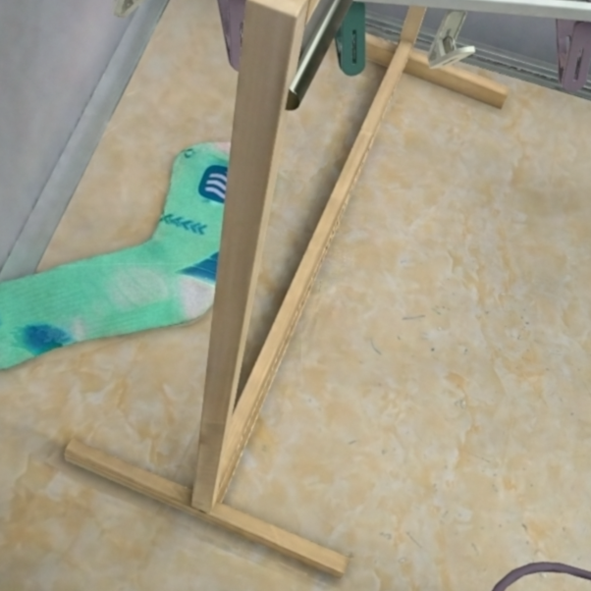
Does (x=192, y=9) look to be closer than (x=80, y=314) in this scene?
No

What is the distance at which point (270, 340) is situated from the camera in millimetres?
857

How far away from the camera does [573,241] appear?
3.351 ft

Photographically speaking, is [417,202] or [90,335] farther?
[417,202]

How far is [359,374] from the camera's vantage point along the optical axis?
90.8 cm

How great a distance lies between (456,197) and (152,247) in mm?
345

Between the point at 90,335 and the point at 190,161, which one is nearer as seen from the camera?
the point at 90,335

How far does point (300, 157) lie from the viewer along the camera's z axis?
3.379ft

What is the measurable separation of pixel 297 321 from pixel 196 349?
10.7cm

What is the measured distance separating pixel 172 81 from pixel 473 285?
0.417 meters

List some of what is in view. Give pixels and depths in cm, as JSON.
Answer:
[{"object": "white hanger", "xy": [587, 14], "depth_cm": 52.2}, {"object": "green sock", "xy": [26, 327], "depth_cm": 87.6}, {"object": "wooden drying rack stand", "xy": [278, 30], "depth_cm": 30.1}]

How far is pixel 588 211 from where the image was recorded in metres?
1.044

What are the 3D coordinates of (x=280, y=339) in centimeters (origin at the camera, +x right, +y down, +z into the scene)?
(-1.4, 4.1, 85.9)

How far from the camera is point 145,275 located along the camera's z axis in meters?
0.922

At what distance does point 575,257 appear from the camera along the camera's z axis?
39.79 inches

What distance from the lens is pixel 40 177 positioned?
0.960 metres

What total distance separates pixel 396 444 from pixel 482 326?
0.543 ft

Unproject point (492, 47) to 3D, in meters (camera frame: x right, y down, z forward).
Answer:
(0.259, -0.327, 1.206)
